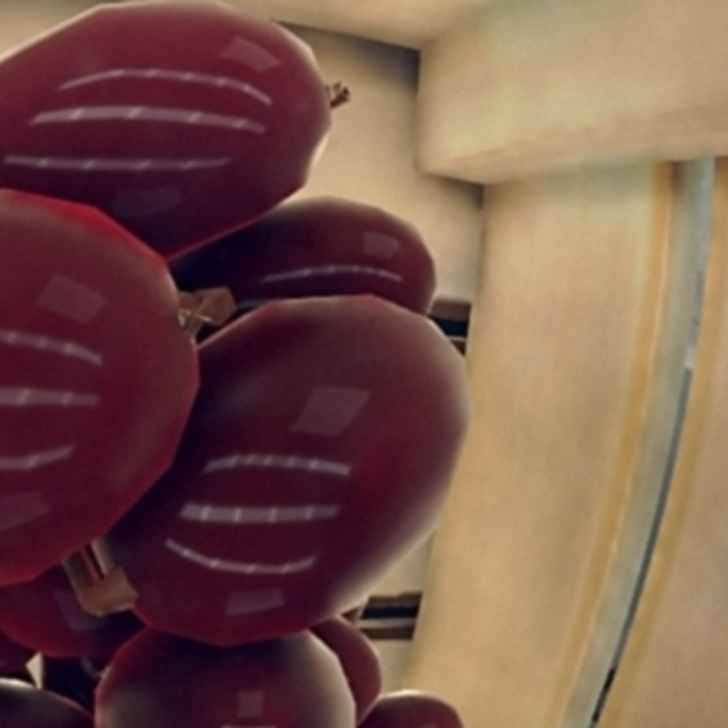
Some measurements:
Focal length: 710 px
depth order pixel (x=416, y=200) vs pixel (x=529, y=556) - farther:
pixel (x=416, y=200)
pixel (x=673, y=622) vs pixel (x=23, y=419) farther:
pixel (x=673, y=622)
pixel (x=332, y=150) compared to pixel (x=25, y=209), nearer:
pixel (x=25, y=209)
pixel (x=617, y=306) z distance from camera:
12 cm
